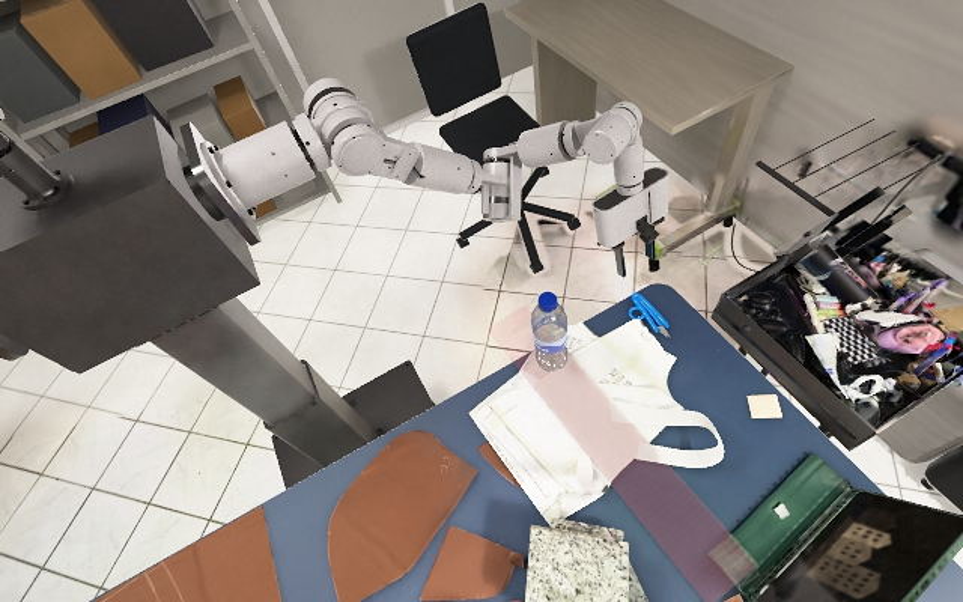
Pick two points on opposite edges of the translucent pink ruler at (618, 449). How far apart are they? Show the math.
True size ≈ 9.6 cm
Edge pixels: (598, 467), (639, 433)
Size in pixels = √((639 - 598)² + (467 - 433)²) = 53 px
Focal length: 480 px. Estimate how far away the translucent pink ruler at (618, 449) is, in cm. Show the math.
Distance = focal length × true size / size in pixels = 480 × 9.6 / 53 = 86.9 cm
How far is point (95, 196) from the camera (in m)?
0.618
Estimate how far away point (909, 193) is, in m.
1.578
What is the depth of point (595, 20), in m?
2.087
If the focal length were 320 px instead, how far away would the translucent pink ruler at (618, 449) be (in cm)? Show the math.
Distance = focal length × true size / size in pixels = 320 × 9.6 / 53 = 58.0 cm
